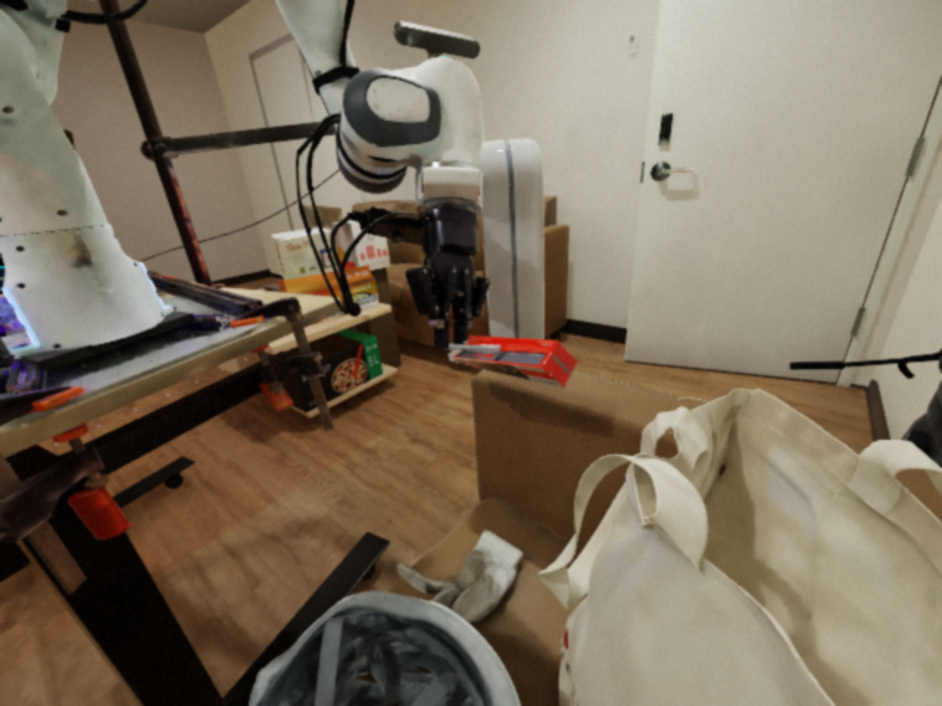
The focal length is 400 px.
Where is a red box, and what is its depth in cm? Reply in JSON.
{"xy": [545, 358], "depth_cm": 41.4}
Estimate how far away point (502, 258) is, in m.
0.79
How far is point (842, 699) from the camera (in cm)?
29.9
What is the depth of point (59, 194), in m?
0.47
